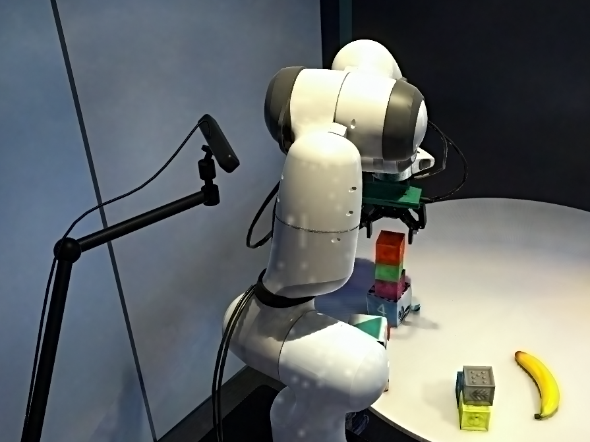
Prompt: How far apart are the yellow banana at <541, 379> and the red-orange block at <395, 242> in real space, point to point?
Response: 1.3 ft

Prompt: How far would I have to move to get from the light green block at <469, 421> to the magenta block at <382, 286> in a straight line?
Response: 1.2 ft

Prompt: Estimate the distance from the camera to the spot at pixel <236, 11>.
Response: 6.7 ft

